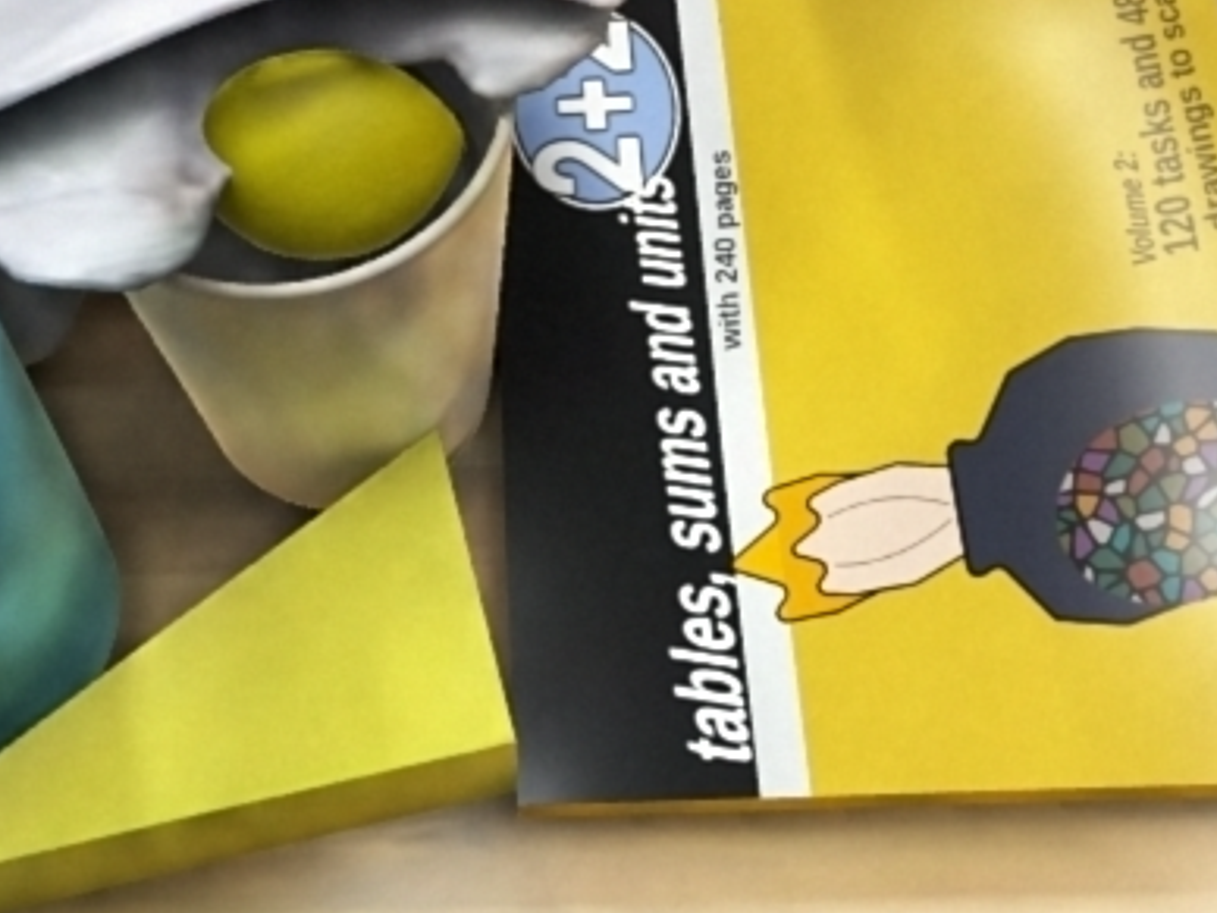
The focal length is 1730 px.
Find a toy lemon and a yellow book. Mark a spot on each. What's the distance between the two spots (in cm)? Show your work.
Toy lemon: pixel (299, 139), depth ≈ 31.3 cm
Yellow book: pixel (851, 531), depth ≈ 39.5 cm
Difference in the image plane ≈ 14.4 cm
Depth difference = 39.5 − 31.3 = 8.2 cm
Total distance = √(difference in the image plane² + depth difference²) = √(14.4² + 8.2²) = 16.6 cm
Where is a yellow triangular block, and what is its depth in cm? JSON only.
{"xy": [246, 701], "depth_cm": 36.2}
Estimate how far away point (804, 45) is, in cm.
46.0
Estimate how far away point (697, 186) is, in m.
0.443
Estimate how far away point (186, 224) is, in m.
0.302
